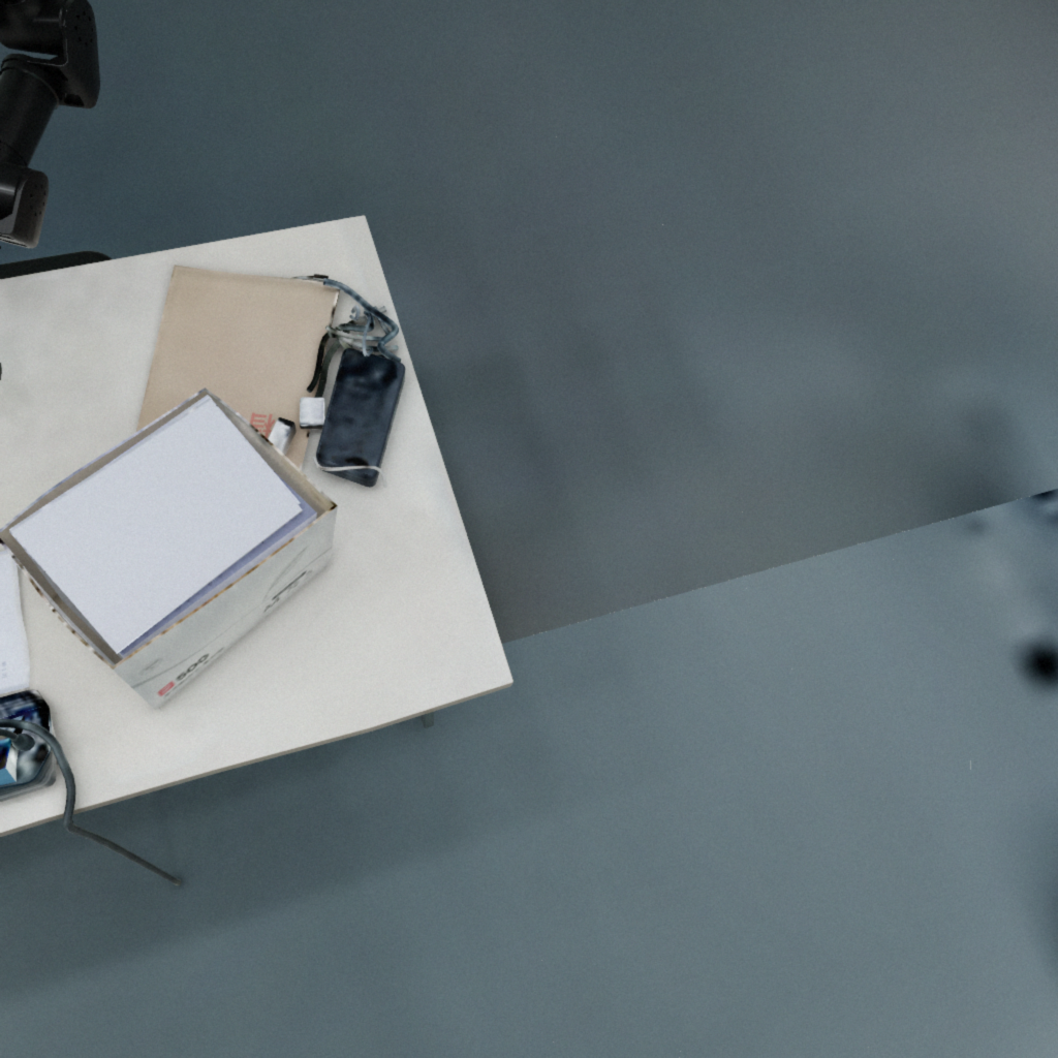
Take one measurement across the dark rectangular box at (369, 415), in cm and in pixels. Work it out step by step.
Actual span ≈ 10.5 cm
Edges: (328, 405), (393, 422)
Span in pixels = √((393 - 328)² + (422 - 405)²) = 67 px
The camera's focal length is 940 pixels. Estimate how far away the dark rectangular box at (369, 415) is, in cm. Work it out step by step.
Distance = focal length · actual span / span in pixels = 940 · 10.5 / 67 = 147.3 cm
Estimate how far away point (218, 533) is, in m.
1.20
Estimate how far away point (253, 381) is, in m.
1.52
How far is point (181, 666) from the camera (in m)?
1.26
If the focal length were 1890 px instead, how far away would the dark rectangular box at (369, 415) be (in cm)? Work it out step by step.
Distance = focal length · actual span / span in pixels = 1890 · 10.5 / 67 = 296.2 cm
